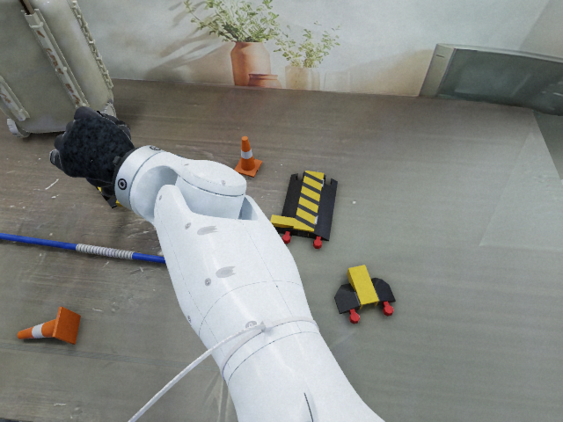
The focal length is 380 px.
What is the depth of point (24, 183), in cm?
70.8
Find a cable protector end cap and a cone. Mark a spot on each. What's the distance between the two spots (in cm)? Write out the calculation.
Cable protector end cap: at (360, 281), depth ≈ 56.5 cm
Cone: at (63, 332), depth ≈ 51.9 cm
Offset in the image plane ≈ 42.2 cm
Depth offset = 56.5 - 51.9 = 4.6 cm
Straight-line distance = √(offset in the image plane² + depth offset²) = √(42.2² + 4.6²) = 42.4 cm
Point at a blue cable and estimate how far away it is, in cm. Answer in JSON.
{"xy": [114, 252], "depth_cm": 60.3}
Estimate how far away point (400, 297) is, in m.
0.573
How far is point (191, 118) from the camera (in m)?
0.808
